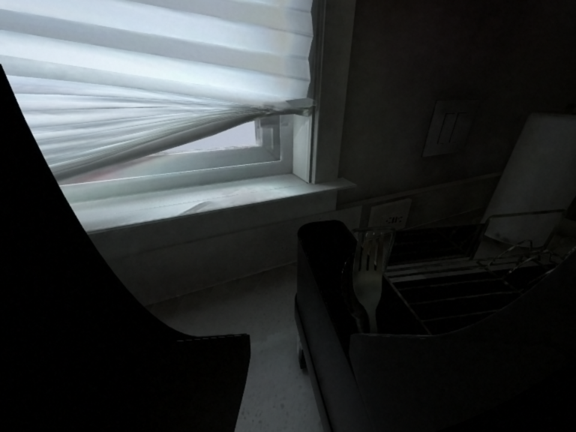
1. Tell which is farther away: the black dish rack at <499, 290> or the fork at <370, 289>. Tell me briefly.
The black dish rack, I'd say.
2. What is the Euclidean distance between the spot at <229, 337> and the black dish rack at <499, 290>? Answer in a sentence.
My estimate is 19 in.
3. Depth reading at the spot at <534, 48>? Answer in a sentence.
The spot at <534, 48> sits about 23 in away.
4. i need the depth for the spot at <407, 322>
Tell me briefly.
Looks like 7 in.
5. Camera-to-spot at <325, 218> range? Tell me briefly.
20 in, roughly.
